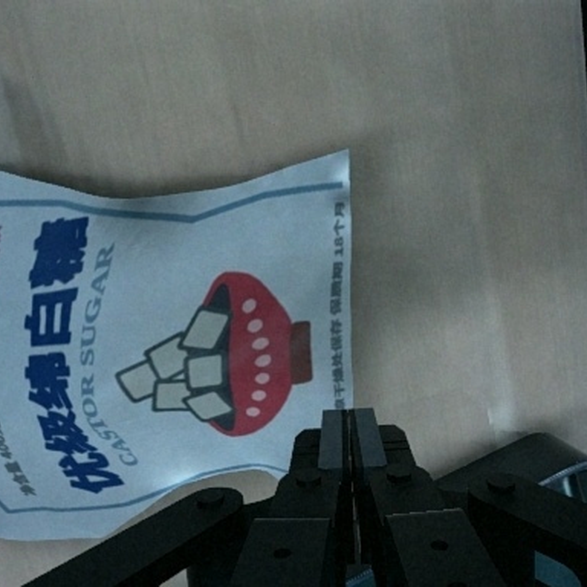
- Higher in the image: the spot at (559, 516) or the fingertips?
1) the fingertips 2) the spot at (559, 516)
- 1) the fingertips
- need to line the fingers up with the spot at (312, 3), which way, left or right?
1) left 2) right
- 1) left
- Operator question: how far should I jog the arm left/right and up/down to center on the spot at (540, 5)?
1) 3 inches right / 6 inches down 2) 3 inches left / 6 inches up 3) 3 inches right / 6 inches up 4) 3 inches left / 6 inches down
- 3) 3 inches right / 6 inches up
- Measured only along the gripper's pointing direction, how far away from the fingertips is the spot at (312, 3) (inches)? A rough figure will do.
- 4 inches
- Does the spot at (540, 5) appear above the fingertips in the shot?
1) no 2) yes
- 2) yes
